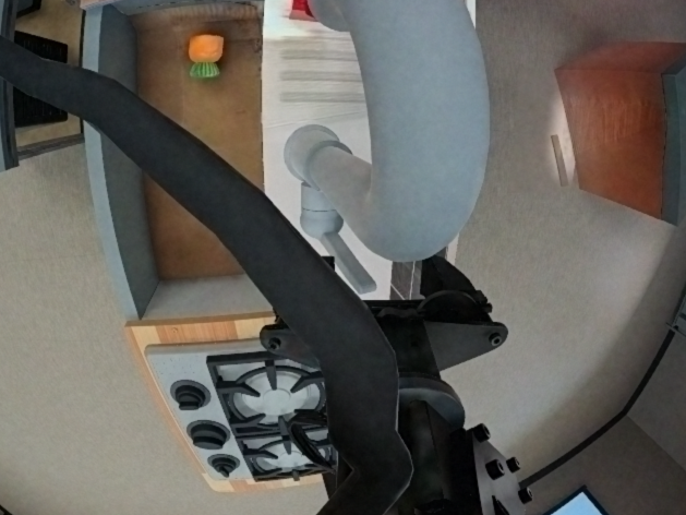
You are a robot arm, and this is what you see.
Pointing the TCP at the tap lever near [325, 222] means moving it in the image up.
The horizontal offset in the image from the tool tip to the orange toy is seventeen centimetres to the left.
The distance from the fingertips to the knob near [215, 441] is thirty-three centimetres.
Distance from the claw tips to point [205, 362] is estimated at twenty-three centimetres.
